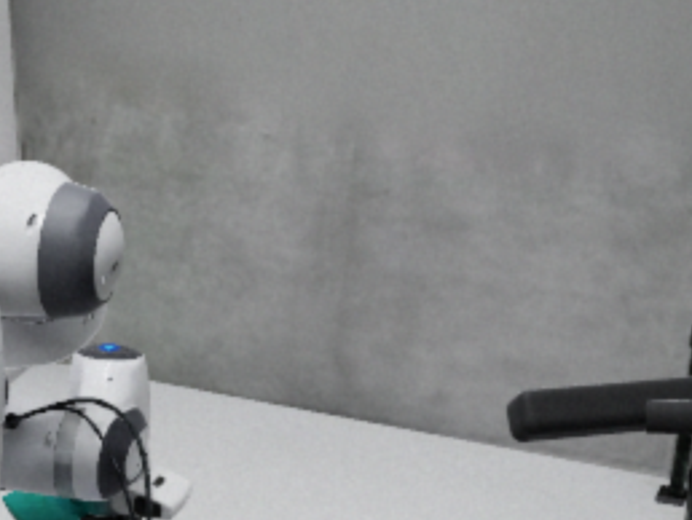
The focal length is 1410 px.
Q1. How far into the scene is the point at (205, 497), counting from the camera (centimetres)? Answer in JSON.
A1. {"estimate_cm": 222}

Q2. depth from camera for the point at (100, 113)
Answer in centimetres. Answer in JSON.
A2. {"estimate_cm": 245}

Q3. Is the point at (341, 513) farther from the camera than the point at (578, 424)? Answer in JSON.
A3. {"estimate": true}

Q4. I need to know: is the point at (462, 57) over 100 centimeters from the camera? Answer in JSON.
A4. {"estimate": true}

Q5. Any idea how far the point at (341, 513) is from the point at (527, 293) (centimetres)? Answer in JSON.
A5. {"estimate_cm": 48}

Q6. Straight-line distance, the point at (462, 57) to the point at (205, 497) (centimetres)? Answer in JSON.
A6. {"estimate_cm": 81}

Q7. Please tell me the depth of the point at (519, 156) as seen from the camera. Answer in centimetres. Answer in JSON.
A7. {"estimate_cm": 228}

